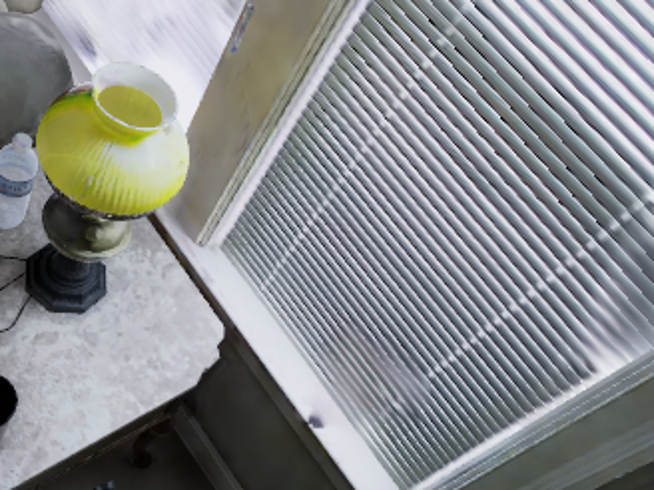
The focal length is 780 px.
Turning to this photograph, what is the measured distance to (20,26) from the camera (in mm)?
1362

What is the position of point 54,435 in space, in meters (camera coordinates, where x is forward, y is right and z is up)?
(1.128, -0.405, -0.281)

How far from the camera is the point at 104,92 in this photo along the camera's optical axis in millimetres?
1080

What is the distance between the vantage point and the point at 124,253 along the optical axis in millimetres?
1363

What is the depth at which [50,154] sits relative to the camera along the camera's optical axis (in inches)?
37.76

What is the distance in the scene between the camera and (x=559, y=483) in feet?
3.564

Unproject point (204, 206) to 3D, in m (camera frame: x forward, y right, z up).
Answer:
(1.441, -0.232, 0.072)

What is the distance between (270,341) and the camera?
4.772 ft

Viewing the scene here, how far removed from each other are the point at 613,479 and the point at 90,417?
29.22 inches

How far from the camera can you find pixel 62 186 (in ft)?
3.167

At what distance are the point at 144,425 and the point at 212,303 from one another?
266 mm

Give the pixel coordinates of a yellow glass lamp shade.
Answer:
[114, 132]

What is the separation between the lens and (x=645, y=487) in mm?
1010
